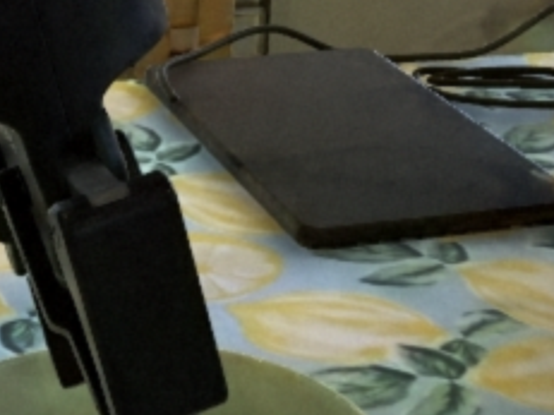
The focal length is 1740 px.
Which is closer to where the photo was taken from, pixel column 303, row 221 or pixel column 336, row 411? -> pixel column 336, row 411
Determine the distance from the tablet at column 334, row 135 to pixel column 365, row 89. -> about 80mm
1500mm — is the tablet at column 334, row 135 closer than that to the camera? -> yes
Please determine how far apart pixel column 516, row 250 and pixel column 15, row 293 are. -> about 233mm
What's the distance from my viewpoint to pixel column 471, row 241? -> about 827mm
